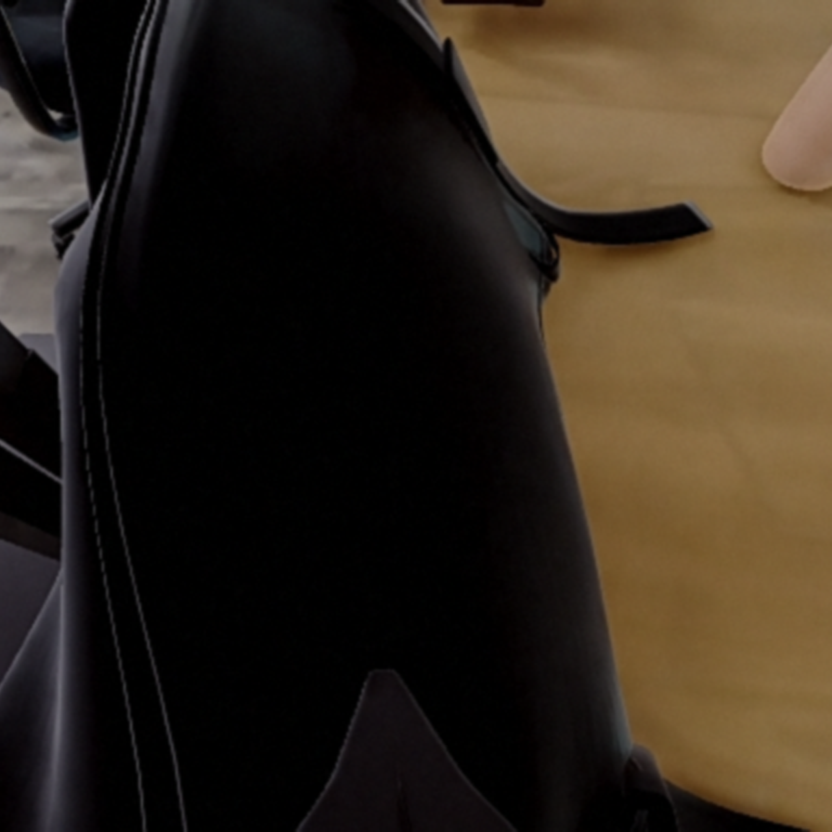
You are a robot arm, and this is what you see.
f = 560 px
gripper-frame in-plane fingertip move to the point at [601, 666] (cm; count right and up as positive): (+6.7, -4.0)
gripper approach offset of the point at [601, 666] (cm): 5.4
